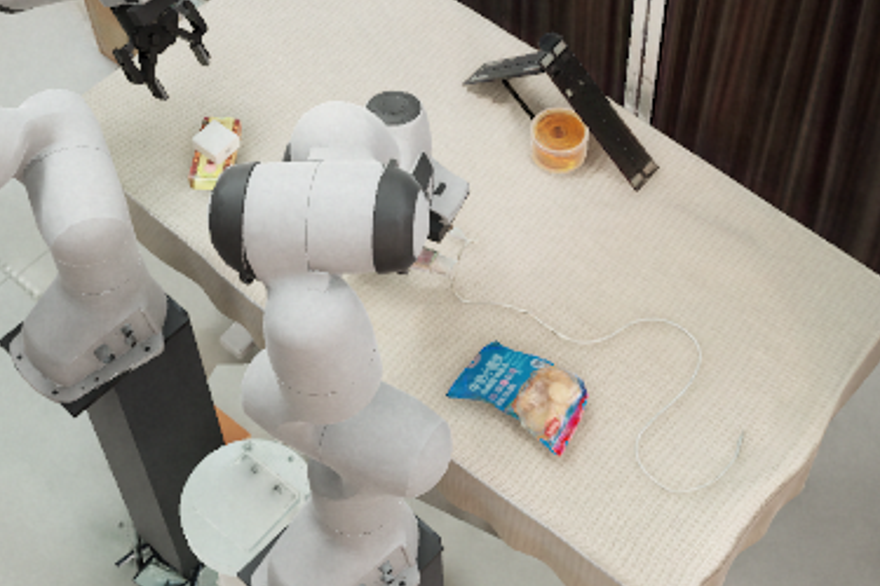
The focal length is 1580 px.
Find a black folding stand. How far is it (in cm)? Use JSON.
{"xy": [569, 78], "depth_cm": 237.2}
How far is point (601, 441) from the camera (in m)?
2.145
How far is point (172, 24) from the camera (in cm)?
228.6
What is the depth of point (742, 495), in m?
2.099
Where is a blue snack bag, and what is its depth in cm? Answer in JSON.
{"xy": [543, 390], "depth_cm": 214.4}
